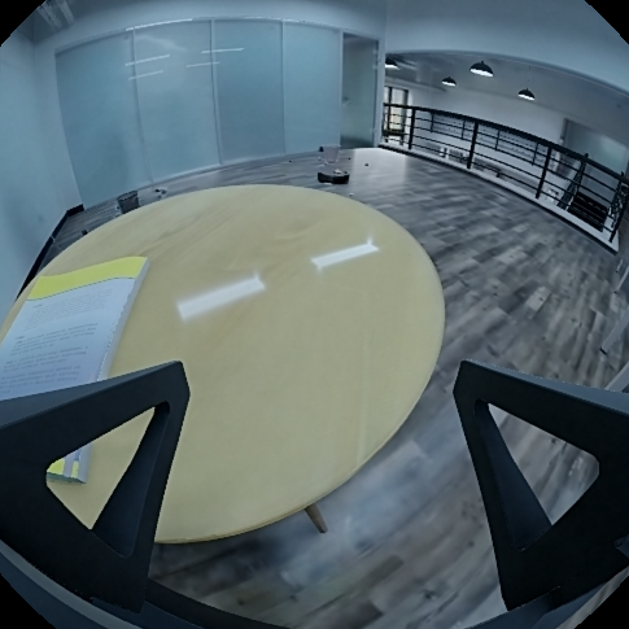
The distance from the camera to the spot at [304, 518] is 670 mm.
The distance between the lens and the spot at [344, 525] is 651 mm.
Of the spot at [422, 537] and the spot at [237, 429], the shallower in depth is the spot at [237, 429].
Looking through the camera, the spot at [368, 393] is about 183 mm away.
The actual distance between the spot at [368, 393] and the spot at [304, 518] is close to 726 mm.
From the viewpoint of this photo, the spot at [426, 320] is 236 mm away.
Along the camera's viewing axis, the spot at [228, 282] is 278 mm out.
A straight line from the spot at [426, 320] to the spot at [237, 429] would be 176 mm long.
